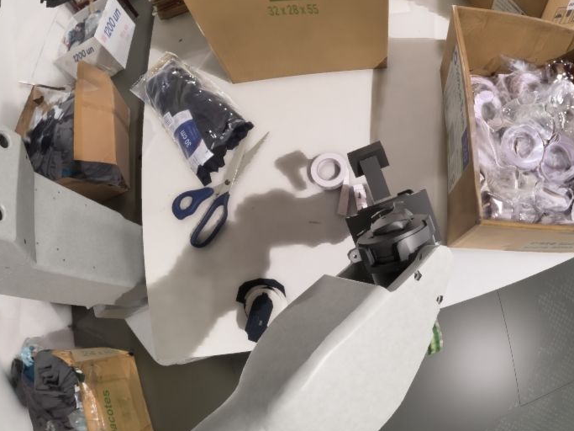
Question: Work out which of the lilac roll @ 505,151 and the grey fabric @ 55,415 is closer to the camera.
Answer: lilac roll

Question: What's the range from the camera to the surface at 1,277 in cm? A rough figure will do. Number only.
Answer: 38

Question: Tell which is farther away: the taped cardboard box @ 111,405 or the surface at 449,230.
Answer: taped cardboard box @ 111,405

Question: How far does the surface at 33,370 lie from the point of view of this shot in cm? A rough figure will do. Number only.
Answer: 116

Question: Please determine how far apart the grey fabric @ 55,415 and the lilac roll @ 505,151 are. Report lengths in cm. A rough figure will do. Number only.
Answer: 187

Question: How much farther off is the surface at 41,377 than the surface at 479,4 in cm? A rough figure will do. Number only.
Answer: 55

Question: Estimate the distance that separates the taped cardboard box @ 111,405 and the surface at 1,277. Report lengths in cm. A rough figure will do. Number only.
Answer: 117

